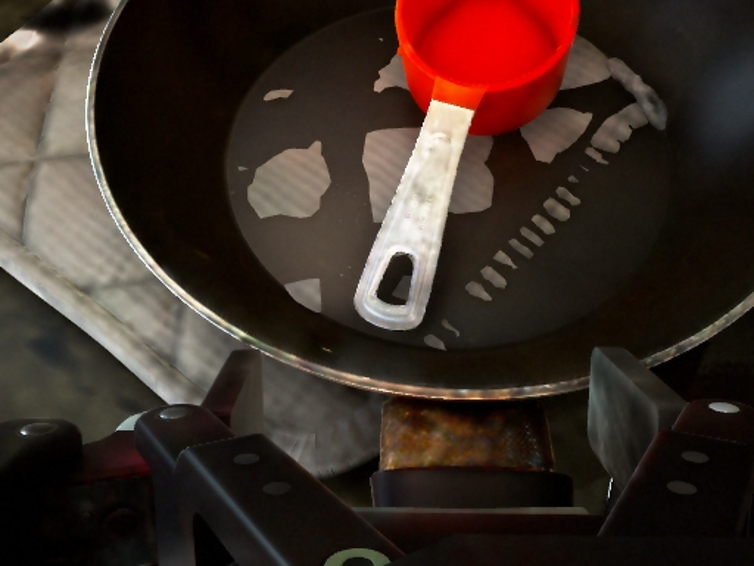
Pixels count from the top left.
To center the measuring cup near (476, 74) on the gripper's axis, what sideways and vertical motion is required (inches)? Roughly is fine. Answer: 1 to the right / 3 up
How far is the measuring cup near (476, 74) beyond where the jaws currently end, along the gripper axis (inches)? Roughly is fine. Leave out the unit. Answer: 4
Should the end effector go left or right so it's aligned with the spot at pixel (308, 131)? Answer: left
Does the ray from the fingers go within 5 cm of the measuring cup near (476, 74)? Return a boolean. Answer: False
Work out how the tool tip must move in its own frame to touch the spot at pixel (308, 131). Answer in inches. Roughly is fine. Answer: 1 to the left / 2 up / 4 forward
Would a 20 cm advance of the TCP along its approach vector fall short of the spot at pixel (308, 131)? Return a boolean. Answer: False
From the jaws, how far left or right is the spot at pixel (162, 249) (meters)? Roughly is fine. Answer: 0.07 to the left
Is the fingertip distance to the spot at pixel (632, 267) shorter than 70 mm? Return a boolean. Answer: False
